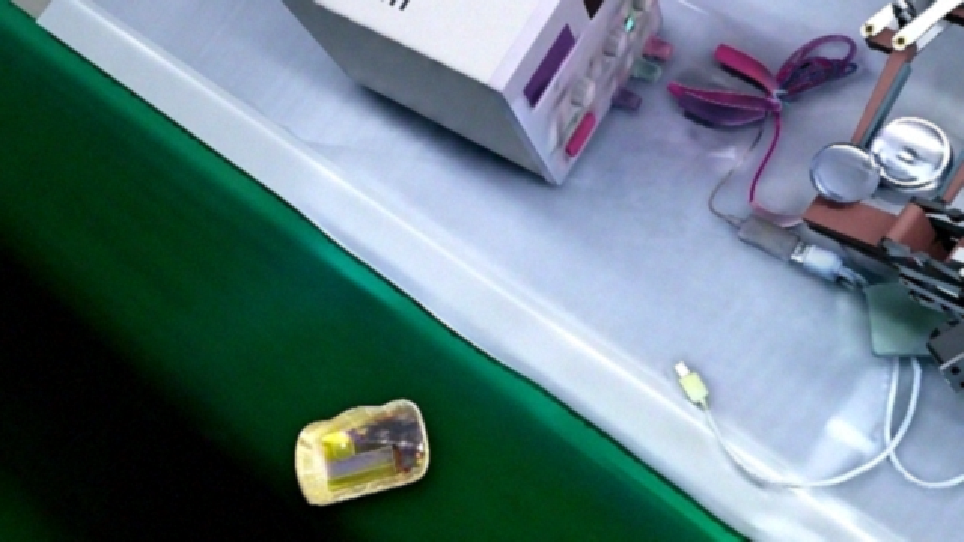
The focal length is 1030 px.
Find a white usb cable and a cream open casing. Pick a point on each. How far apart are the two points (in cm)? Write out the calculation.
White usb cable: pixel (699, 390), depth ≈ 65.3 cm
Cream open casing: pixel (402, 453), depth ≈ 70.1 cm
Difference in the image plane ≈ 19.7 cm
Depth difference = 70.1 - 65.3 = 4.8 cm
Straight-line distance = √(difference in the image plane² + depth difference²) = √(19.7² + 4.8²) = 20.3 cm
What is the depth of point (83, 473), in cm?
79.2
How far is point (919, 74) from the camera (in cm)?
67.9
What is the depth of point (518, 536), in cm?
67.7
